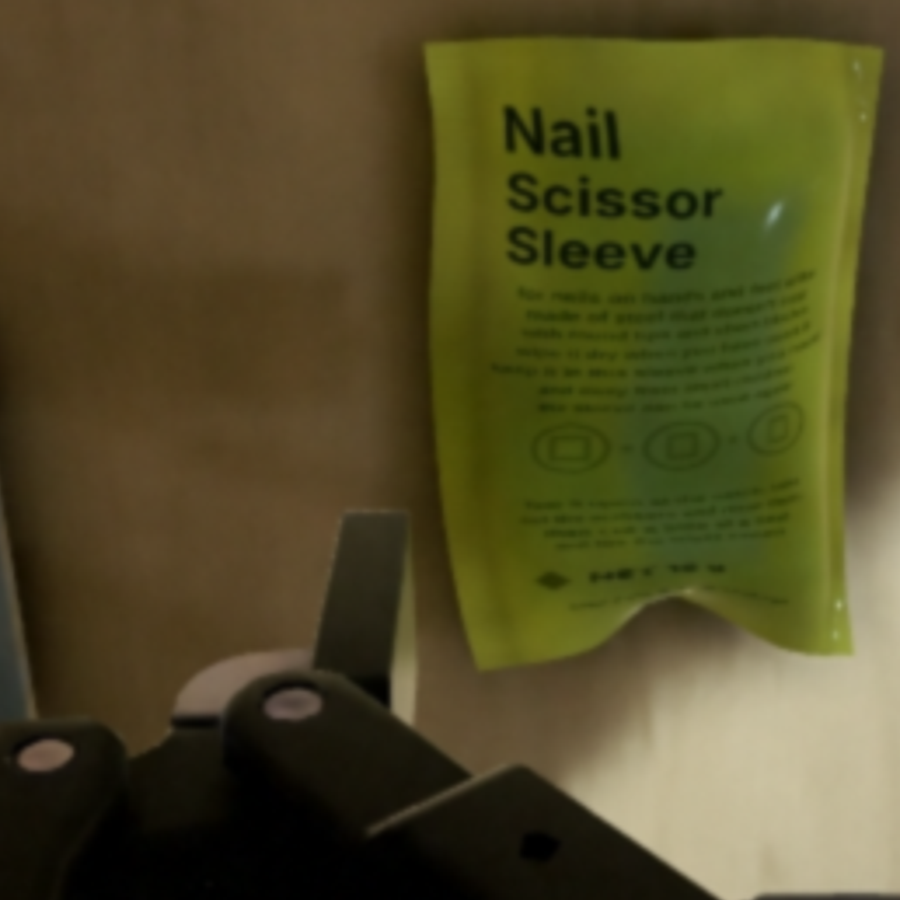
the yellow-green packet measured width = 2.5 in.
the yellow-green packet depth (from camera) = 8.1 in.
